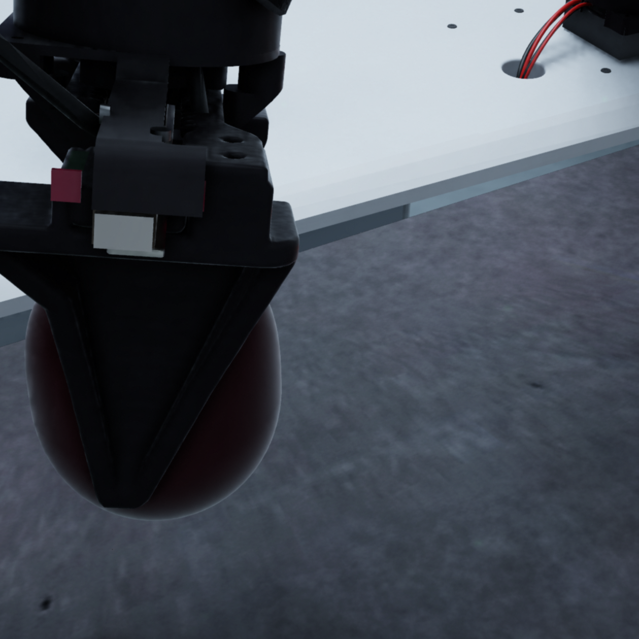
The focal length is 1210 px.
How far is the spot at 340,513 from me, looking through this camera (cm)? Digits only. 42.5
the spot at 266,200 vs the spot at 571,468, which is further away spot at 571,468
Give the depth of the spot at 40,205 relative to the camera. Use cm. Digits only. 22.0
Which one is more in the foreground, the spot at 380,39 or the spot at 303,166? spot at 303,166
